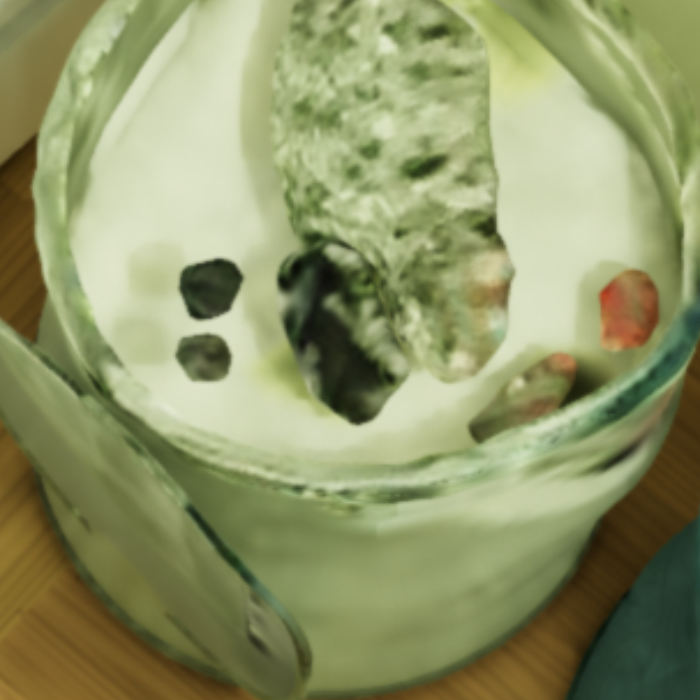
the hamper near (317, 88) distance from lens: 397 cm
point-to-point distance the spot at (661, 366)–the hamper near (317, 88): 31 cm
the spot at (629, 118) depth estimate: 406 cm
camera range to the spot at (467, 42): 393 cm
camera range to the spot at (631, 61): 396 cm
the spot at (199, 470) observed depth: 389 cm
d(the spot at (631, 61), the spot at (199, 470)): 41 cm
